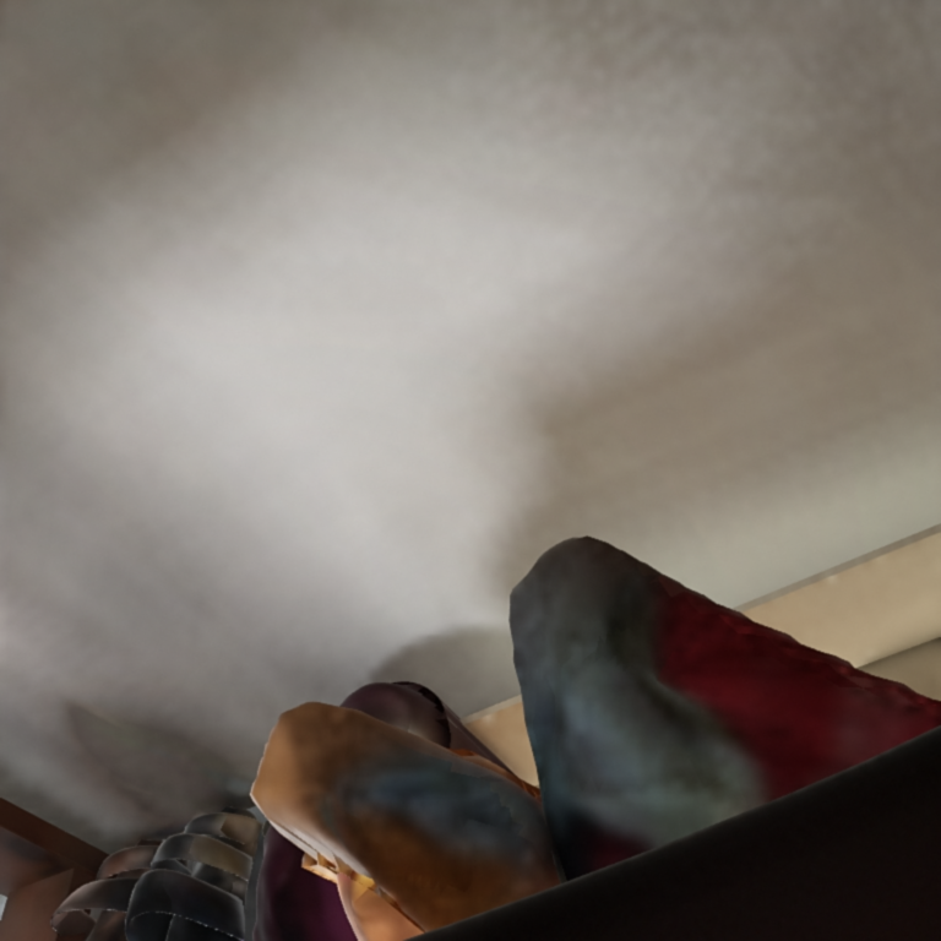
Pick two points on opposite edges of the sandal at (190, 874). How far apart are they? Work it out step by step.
Physical size: about 7.6 cm
Edges: (149, 868), (247, 884)
Apparent size = sqrt((247 - 149)^2 + (884 - 868)^2) = 99 px
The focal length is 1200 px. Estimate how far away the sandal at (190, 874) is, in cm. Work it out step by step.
Depth = focal length * physical size / apparent size = 1200 * 7.6 / 99 = 92.1 cm
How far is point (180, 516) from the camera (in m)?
0.764
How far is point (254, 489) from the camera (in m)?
0.744
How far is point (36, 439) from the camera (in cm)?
72.4
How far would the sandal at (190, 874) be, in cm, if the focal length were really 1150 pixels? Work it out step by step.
Depth = focal length * physical size / apparent size = 1150 * 7.6 / 99 = 88.3 cm
